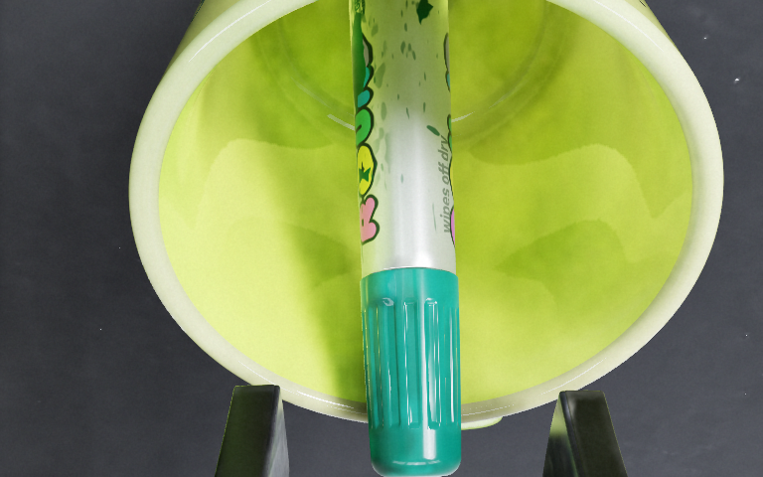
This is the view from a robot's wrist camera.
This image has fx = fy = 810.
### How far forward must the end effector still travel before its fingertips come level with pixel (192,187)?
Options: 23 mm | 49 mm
23 mm

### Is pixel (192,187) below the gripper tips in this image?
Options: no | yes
no

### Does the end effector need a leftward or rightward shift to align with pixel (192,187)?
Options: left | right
left

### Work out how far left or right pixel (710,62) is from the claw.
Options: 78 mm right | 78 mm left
78 mm right

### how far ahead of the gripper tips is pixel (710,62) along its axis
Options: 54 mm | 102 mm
102 mm

